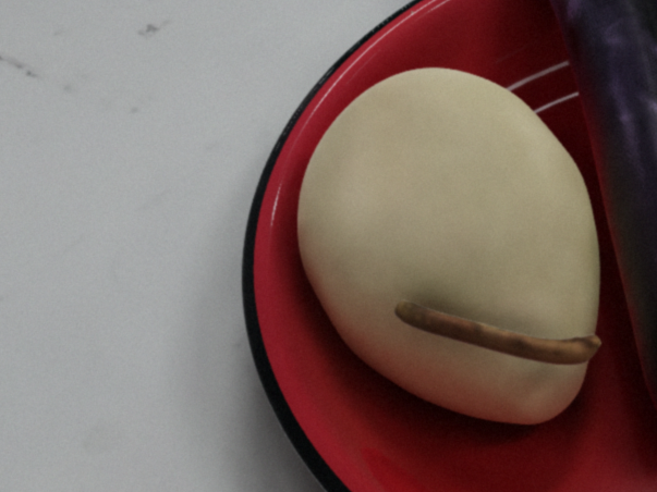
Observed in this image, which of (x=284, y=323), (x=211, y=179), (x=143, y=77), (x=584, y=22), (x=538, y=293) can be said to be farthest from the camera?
(x=143, y=77)

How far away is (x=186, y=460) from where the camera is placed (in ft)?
1.10

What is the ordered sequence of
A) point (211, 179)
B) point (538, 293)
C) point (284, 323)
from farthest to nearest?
point (211, 179) → point (284, 323) → point (538, 293)

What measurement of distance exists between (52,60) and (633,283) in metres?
0.24

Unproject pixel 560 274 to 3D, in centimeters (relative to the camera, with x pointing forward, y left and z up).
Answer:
(29.7, -5.3, -0.7)

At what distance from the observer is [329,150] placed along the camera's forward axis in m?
0.32

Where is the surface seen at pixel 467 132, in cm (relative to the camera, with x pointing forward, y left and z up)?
(30.3, -3.2, 2.6)

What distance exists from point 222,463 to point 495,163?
0.344 feet

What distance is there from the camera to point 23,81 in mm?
455

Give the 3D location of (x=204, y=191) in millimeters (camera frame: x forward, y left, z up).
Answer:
(403, 38, 17)

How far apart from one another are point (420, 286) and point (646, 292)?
0.170ft

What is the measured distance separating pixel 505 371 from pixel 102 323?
128 millimetres

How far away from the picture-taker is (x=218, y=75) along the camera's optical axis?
440mm

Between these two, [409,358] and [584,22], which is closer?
[409,358]

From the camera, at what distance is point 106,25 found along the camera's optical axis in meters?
0.47

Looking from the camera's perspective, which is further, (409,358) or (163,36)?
(163,36)

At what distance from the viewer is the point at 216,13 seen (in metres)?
0.46

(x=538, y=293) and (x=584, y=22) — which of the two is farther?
(x=584, y=22)

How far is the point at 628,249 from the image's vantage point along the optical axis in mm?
310

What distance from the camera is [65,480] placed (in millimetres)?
339

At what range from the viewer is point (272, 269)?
0.33 meters

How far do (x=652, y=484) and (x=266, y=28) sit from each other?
0.22 metres

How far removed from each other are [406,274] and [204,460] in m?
0.08
